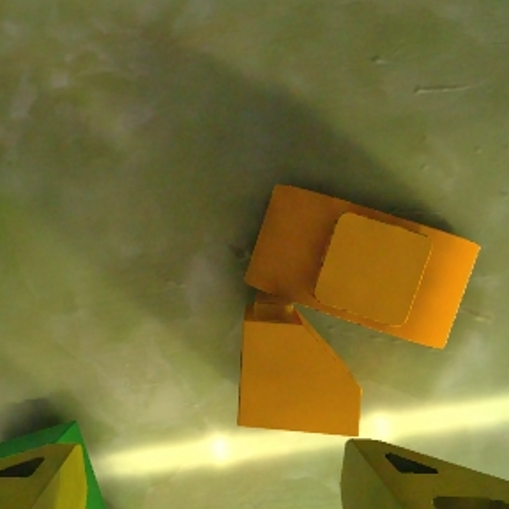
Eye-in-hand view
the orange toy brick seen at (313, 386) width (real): 3 centimeters
